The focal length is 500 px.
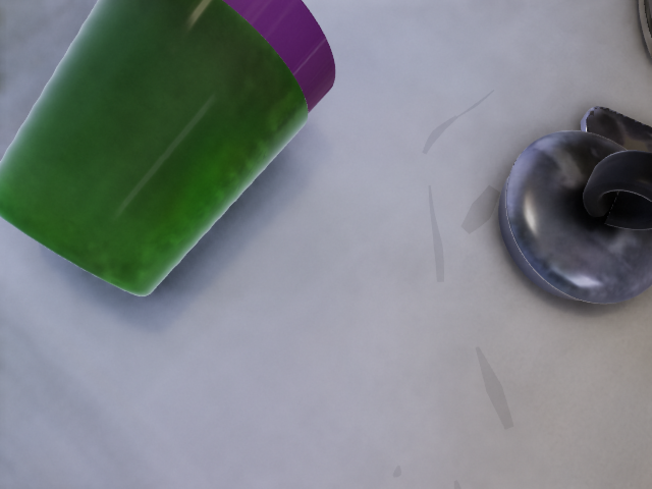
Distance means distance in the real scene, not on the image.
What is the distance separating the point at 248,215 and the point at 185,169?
0.059 meters

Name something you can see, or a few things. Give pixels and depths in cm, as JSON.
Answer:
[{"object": "green purple cup", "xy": [106, 185], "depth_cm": 13.6}]

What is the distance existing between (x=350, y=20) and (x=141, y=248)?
0.154 metres

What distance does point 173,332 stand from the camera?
0.186 metres

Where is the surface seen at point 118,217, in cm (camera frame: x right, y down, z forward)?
(-5.7, -0.7, 13.9)

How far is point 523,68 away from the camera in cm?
24.4

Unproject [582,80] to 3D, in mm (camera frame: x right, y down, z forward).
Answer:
(126, -80, 247)

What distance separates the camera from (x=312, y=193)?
0.686ft

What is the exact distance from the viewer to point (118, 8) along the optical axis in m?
0.141

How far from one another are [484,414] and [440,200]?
0.089m

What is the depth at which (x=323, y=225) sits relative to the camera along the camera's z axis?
0.206 meters

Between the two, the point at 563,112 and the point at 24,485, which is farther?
the point at 563,112

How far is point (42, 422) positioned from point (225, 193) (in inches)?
3.71

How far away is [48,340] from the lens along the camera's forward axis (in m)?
0.178

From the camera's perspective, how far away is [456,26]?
0.803 ft

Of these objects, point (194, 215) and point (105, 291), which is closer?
point (194, 215)

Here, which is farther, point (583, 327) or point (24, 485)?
point (583, 327)

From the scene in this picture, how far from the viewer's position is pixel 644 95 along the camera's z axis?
0.821 feet
